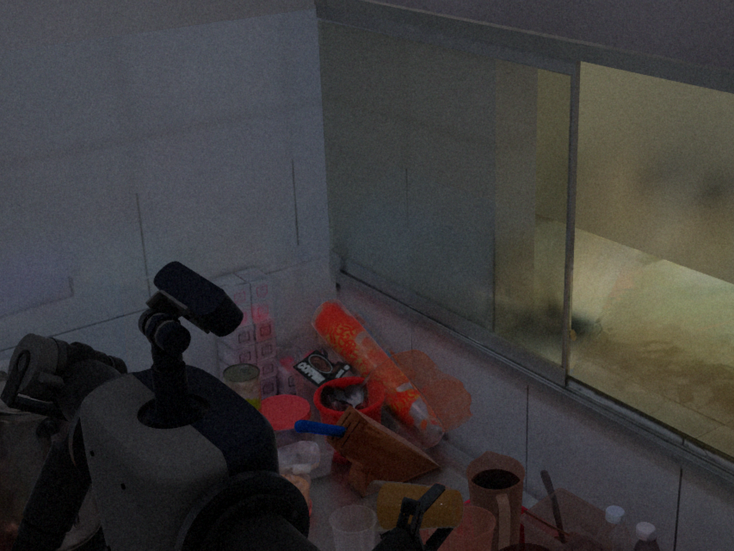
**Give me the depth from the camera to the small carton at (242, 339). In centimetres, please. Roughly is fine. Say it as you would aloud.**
Two hundred fifty-nine centimetres.

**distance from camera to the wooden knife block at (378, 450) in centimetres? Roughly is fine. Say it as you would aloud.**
Two hundred thirty-seven centimetres.

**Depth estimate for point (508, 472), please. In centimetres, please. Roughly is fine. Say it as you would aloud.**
Two hundred nineteen centimetres.

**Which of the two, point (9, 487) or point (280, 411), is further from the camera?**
Point (280, 411).

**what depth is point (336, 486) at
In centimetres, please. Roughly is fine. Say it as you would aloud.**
Two hundred forty-four centimetres.

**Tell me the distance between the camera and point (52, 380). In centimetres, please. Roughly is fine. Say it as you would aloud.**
One hundred sixty-five centimetres.

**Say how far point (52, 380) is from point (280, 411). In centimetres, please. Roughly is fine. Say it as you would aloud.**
Ninety-eight centimetres.

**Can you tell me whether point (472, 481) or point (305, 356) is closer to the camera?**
Point (472, 481).

